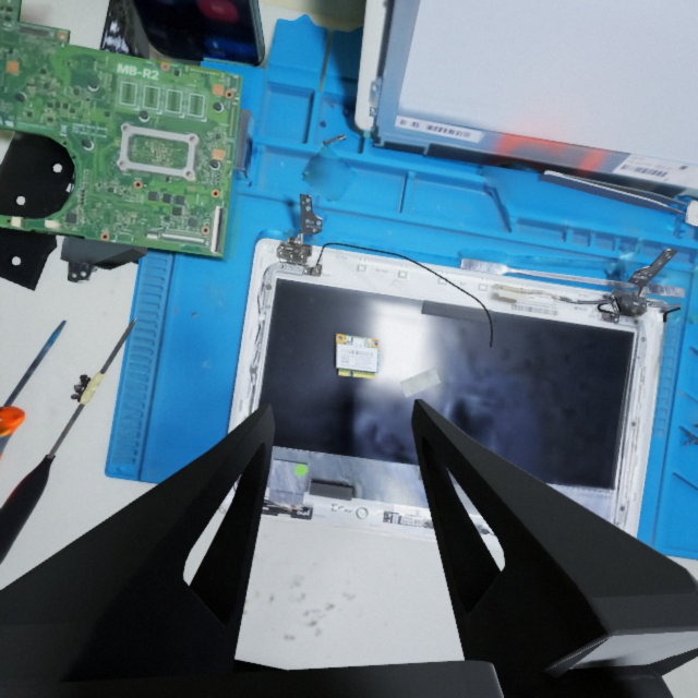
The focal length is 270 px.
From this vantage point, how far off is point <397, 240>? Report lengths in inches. It's roughly 7.7 inches from the lens.
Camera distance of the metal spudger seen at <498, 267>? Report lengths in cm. It's roughly 19.5 centimetres from the lens.
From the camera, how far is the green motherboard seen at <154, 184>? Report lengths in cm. Roughly 17.1 centimetres from the viewpoint.
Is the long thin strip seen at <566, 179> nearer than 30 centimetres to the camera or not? Yes
